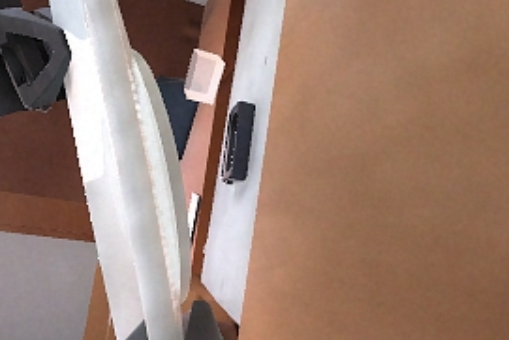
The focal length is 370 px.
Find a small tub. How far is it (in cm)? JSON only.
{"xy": [198, 85], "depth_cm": 95.1}
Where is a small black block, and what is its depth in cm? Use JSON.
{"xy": [237, 139], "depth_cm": 48.9}
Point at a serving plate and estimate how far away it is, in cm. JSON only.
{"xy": [124, 231], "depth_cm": 23.3}
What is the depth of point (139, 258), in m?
0.053
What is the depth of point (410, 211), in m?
0.183
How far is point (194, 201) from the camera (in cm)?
96.0
